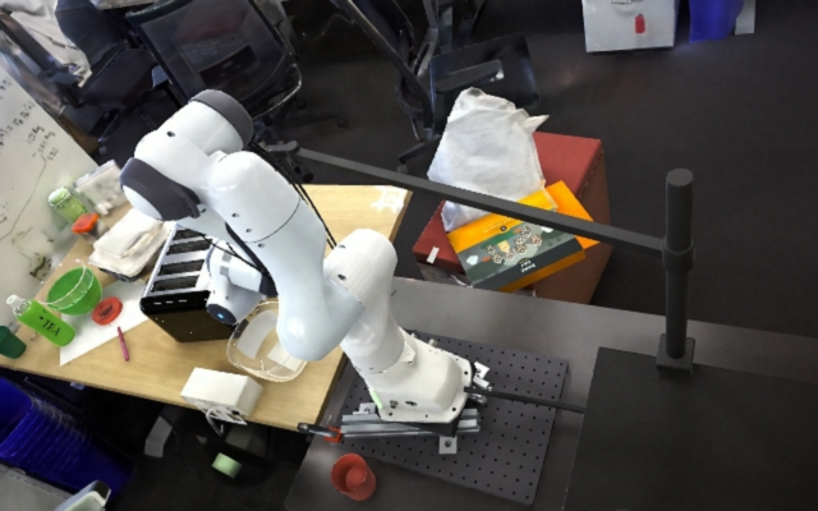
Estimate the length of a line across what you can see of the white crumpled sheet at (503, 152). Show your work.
Real size ≈ 29.2 cm
Opposite edges: (444, 130), (540, 166)
Size in the image = sqrt((540 - 444)^2 + (166 - 130)^2) = 103 px
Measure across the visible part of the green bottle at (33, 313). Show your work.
Real size ≈ 21.3 cm
Opposite edges: (8, 297), (72, 340)
Size in the image = sqrt((72 - 8)^2 + (340 - 297)^2) = 77 px
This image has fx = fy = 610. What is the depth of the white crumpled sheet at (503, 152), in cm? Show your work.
Depth = focal length * real size / size in the image = 610 * 29.2 / 103 = 172.9 cm
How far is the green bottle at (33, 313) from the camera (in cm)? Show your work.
Depth = focal length * real size / size in the image = 610 * 21.3 / 77 = 168.7 cm
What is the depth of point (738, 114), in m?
2.492
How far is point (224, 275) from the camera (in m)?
1.231
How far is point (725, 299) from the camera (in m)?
2.030
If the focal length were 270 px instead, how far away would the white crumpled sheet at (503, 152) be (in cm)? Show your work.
Depth = focal length * real size / size in the image = 270 * 29.2 / 103 = 76.5 cm
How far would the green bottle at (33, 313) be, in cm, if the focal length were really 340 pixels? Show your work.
Depth = focal length * real size / size in the image = 340 * 21.3 / 77 = 94.1 cm
